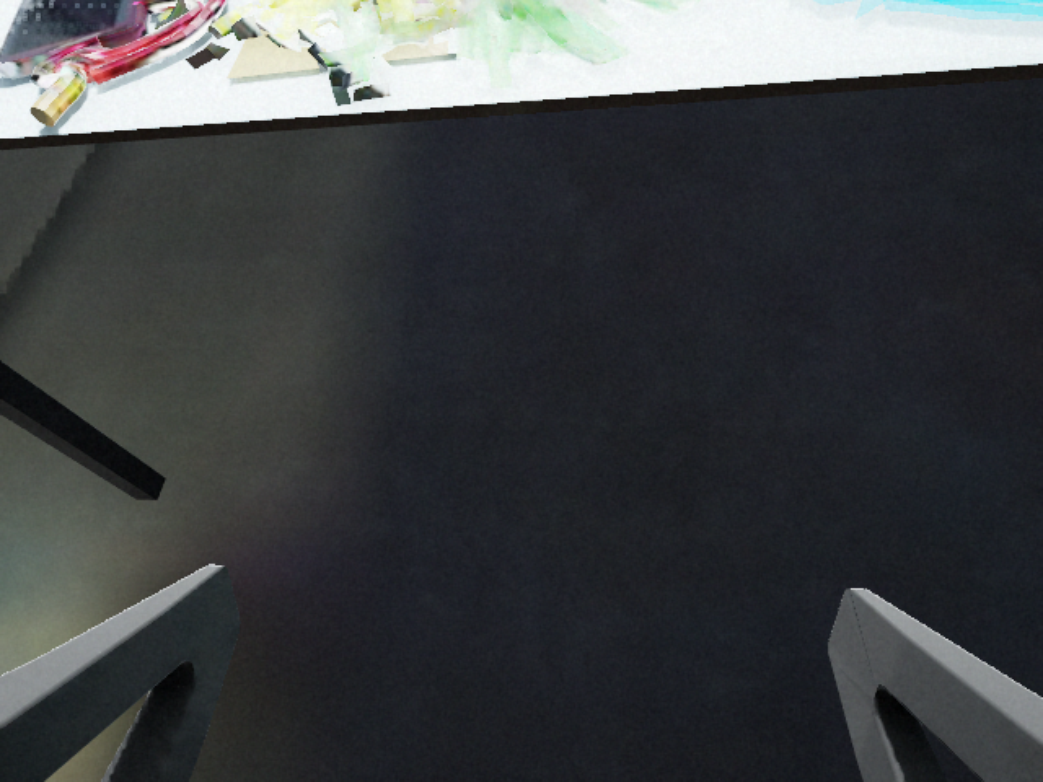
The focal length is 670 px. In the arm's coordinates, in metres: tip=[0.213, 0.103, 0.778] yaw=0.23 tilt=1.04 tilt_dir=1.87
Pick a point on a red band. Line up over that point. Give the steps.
Red band: at (137, 59)
Where the gripper would land: (616, 780)
Gap right in the image ≈ -0.234 m
Gap up in the image ≈ 0.313 m
Image right, in the arm's axes = (cos(yaw), sin(yaw)) = (cos(0.23), sin(0.23)) = (0.974, 0.228)
Image up, in the arm's axes = (-sin(yaw), cos(yaw)) = (-0.228, 0.974)
Move = gap right × image right + gap up × image up = -0.234 × (0.974, 0.228) + 0.313 × (-0.228, 0.974) = (-0.299, 0.252) m
New position = tip + move = (0.213, 0.103) + (-0.299, 0.252) = (-0.086, 0.355) m
Length of the move = √((-0.299)² + 0.252²) = 0.391 m
Already lined up (within 0.02 m)? 0.391 ≥ 0.02, so no
